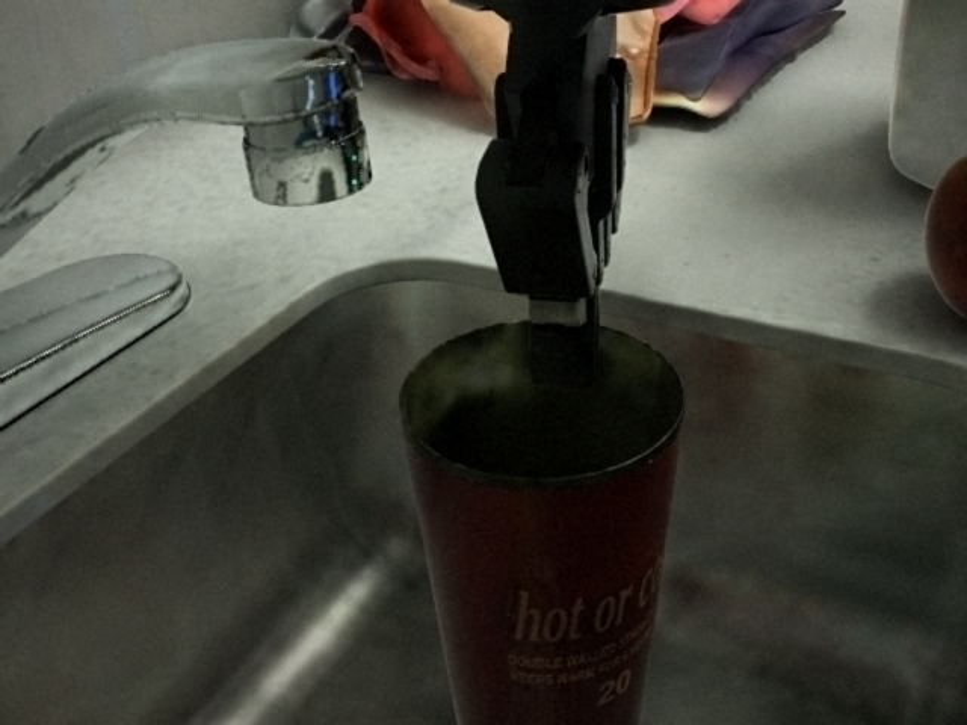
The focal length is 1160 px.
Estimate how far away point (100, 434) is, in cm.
37.2
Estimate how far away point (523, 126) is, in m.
0.315
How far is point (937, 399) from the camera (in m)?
0.403
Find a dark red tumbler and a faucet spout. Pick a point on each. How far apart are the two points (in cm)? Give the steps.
Dark red tumbler: pixel (505, 538), depth ≈ 33.2 cm
Faucet spout: pixel (315, 117), depth ≈ 20.1 cm
Gap in the image plane ≈ 10.0 cm
Depth gap = 33.2 − 20.1 = 13.1 cm
Total distance = √(gap in the image plane² + depth gap²) = √(10.0² + 13.1²) = 16.5 cm
